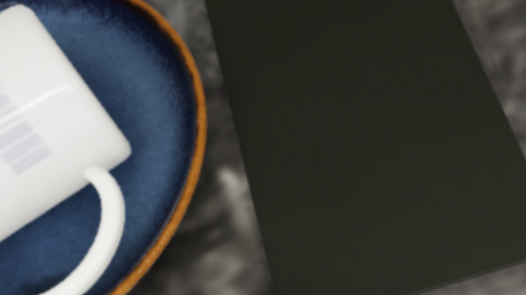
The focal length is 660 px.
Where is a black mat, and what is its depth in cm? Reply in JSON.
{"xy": [359, 122], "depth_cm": 33.7}
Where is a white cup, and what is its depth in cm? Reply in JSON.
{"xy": [5, 83], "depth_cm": 25.6}
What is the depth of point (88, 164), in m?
0.282
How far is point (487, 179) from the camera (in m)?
0.320
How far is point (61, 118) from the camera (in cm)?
26.4
